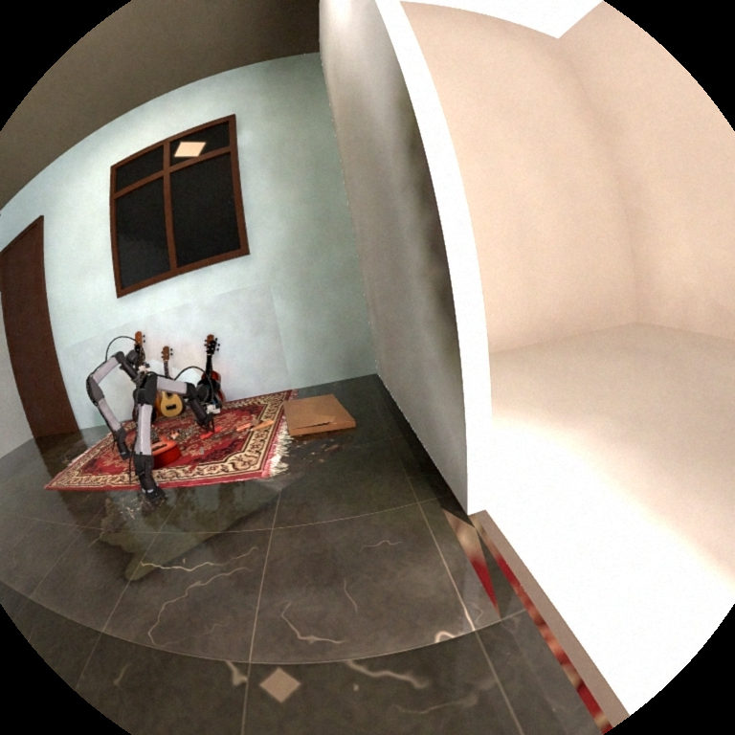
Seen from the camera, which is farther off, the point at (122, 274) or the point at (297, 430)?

point at (122, 274)

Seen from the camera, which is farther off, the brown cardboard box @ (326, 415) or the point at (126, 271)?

point at (126, 271)

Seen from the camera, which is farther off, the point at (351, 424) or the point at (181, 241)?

point at (181, 241)

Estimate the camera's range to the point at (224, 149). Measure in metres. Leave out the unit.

1.56

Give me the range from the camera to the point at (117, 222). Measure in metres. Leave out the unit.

1.57

